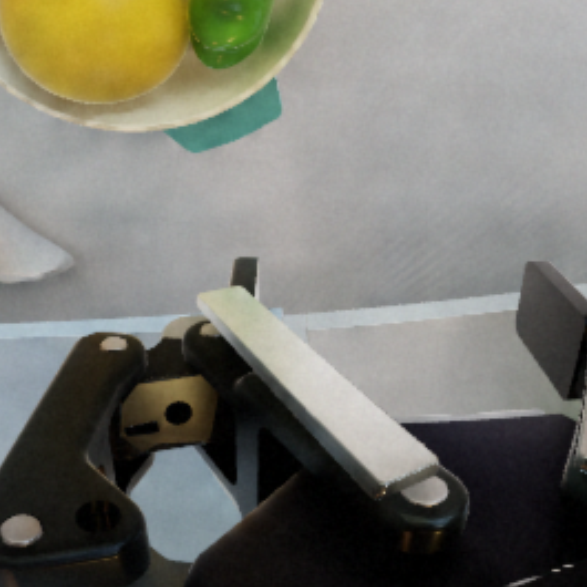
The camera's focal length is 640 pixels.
Q: Of the spot at pixel column 450, row 18 and the yellow toy food located at column 116, row 3, which one is farther from the camera?
A: The spot at pixel column 450, row 18
Q: How far is the spot at pixel column 481, row 52 from me, looking through this camera?
A: 0.248 meters
Q: Give me the depth of the spot at pixel column 131, row 574.
A: 0.075 meters
Q: the depth at the spot at pixel column 63, row 125?
A: 0.269 meters
Q: From this vantage point, how far off is the spot at pixel column 309, row 291?
A: 0.348 meters
Q: Who's farther from the camera here, the spot at pixel column 87, row 583 or the spot at pixel column 583, row 80?
A: The spot at pixel column 583, row 80
